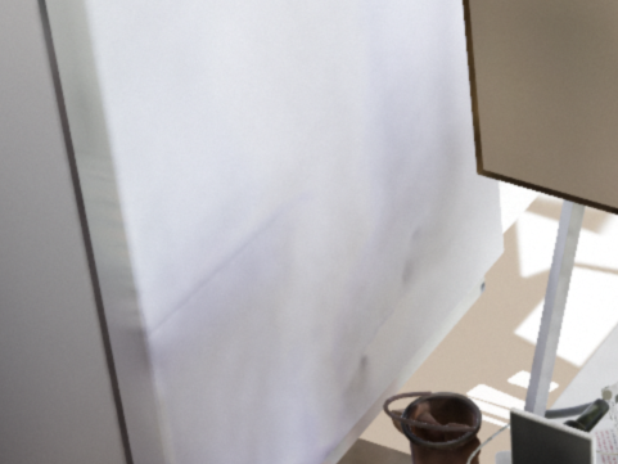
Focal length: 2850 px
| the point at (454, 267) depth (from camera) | 3.67 m |
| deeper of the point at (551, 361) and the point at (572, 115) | The point at (551, 361) |
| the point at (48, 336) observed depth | 3.17 m |
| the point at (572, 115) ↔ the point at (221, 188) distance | 1.21 m |
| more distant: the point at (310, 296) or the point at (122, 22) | The point at (310, 296) |
